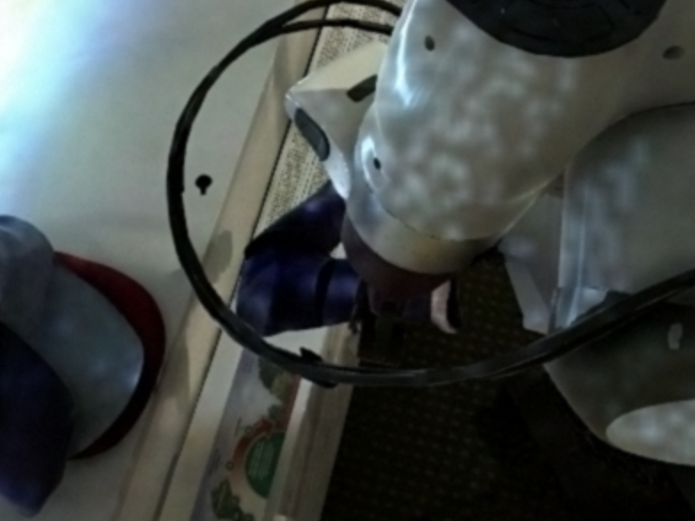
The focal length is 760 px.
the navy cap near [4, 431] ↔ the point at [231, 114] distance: 39 cm
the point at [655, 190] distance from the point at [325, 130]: 16 cm
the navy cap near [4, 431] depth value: 61 cm
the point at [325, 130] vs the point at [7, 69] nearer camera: the point at [325, 130]
